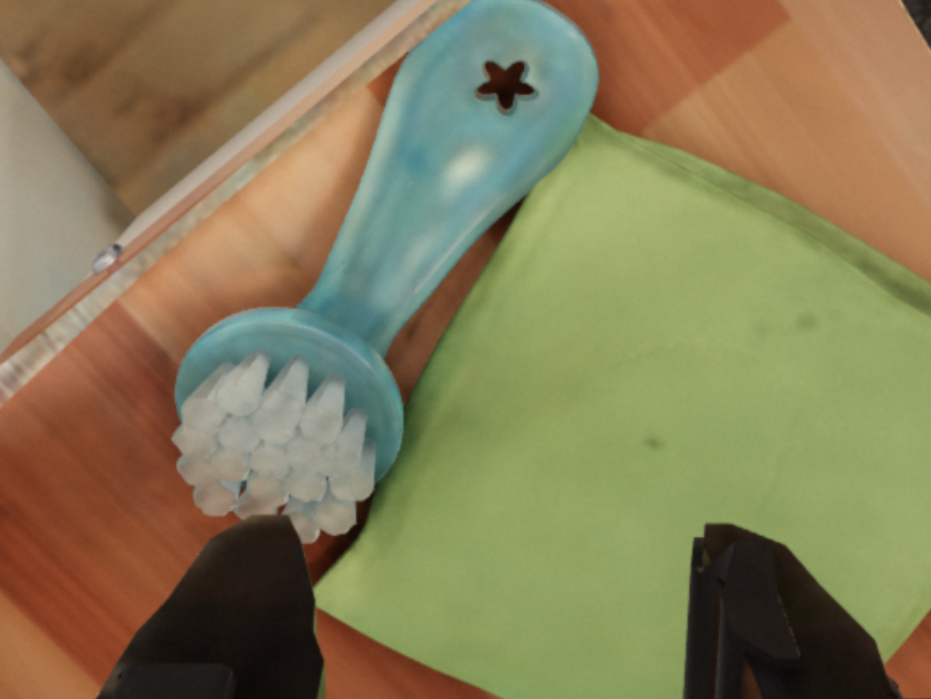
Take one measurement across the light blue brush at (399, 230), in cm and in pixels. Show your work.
Real size ~ 9.9 cm
Opposite edges: (222, 516), (542, 1)
Apparent size = sqrt((542 - 222)**2 + (516 - 1)**2) = 606 px
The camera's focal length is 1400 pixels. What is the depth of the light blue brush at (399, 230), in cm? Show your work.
Distance from the camera = focal length * real size / apparent size = 1400 * 9.9 / 606 = 22.9 cm
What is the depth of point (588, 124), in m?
0.224
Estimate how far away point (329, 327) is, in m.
0.228
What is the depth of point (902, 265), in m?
0.233
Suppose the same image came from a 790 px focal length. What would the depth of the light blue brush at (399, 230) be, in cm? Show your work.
Distance from the camera = focal length * real size / apparent size = 790 * 9.9 / 606 = 12.9 cm
